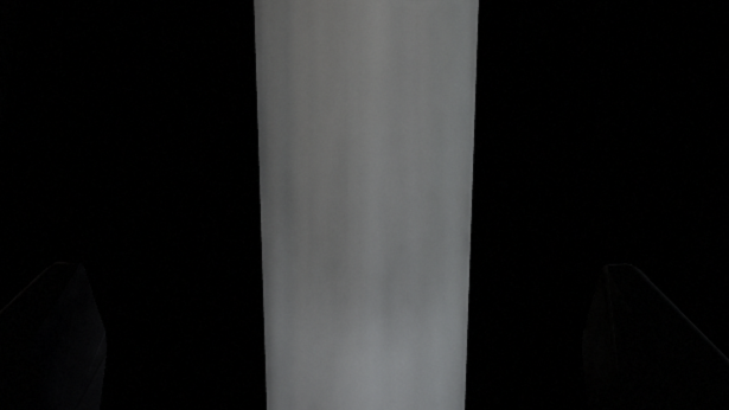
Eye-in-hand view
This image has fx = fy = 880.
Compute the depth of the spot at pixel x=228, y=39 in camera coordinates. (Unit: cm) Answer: 15.1
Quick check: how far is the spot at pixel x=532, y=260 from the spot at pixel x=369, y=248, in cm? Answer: 4.7
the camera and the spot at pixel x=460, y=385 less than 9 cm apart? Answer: No
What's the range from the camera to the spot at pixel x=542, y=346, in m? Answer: 0.167
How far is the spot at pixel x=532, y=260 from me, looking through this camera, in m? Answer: 0.162
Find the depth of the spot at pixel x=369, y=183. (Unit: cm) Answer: 12.4
